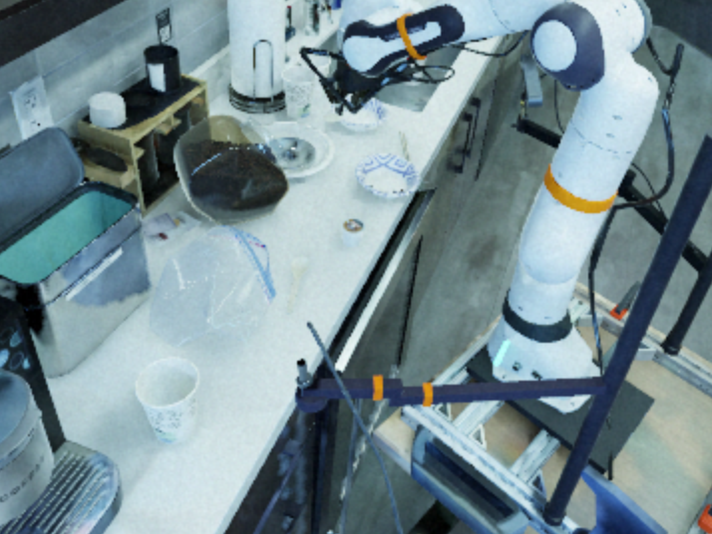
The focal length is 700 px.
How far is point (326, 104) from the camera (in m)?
1.89
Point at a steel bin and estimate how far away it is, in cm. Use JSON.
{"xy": [70, 226], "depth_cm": 118.5}
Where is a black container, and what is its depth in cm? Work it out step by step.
Location: (170, 84)
Endpoints: (164, 43), (164, 95)
Size in the image = 95 - 43 = 52 px
Physical size ≈ 11.0 cm
Depth = focal length × physical size / size in the image = 700 × 11.0 / 52 = 148.1 cm
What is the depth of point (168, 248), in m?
1.39
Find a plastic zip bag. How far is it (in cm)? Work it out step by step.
Location: (230, 283)
Endpoints: (155, 288), (273, 281)
Size in the image = √((273 - 155)² + (288 - 281)²) = 118 px
Physical size ≈ 21.5 cm
Depth = focal length × physical size / size in the image = 700 × 21.5 / 118 = 127.5 cm
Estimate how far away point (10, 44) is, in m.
0.74
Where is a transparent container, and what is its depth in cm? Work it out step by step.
Location: (222, 188)
Endpoints: (208, 117), (258, 218)
Size in the image = √((258 - 208)² + (218 - 117)²) = 113 px
Physical size ≈ 23.3 cm
Depth = focal length × physical size / size in the image = 700 × 23.3 / 113 = 144.3 cm
